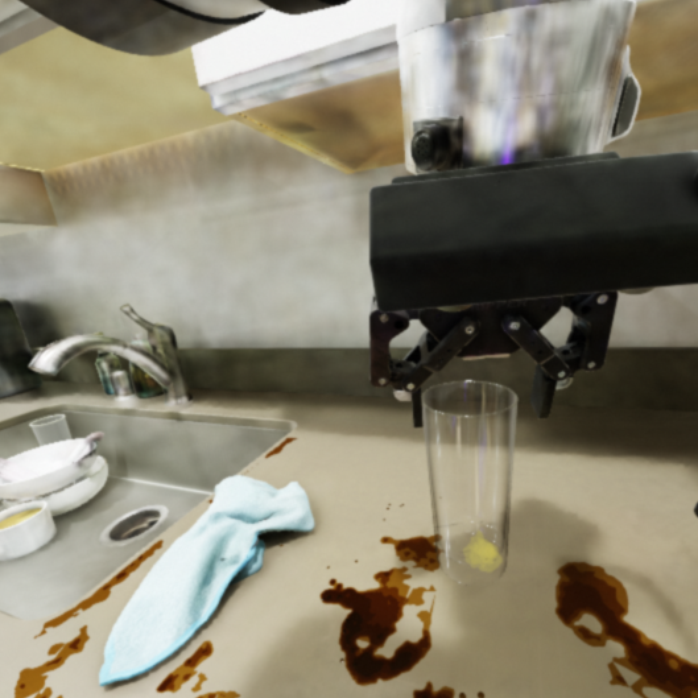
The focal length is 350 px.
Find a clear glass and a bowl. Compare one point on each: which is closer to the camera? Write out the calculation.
Clear glass: at (471, 453), depth ≈ 24.9 cm
Bowl: at (52, 453), depth ≈ 80.5 cm
Comparison: 24.9 < 80.5
Closer: clear glass
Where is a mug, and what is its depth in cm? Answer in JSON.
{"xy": [13, 542], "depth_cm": 62.3}
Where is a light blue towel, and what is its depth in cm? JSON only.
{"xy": [219, 548], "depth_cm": 31.8}
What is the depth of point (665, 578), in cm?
28.6
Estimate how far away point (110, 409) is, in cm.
81.7
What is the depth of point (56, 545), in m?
0.66
